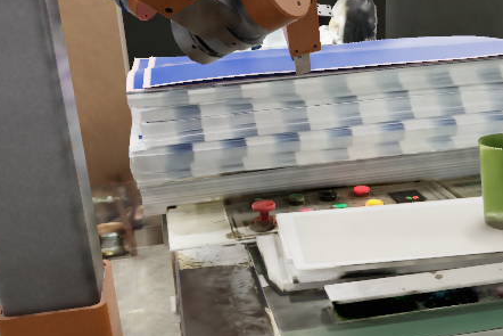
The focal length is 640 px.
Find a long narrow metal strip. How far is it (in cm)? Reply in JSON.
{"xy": [378, 294], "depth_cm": 74.6}
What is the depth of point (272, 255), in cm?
90.3
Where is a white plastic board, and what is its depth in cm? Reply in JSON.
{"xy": [410, 236], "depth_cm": 87.3}
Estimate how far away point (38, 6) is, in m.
0.676
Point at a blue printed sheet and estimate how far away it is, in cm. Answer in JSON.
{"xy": [398, 54], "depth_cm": 108.5}
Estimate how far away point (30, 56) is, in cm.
69.2
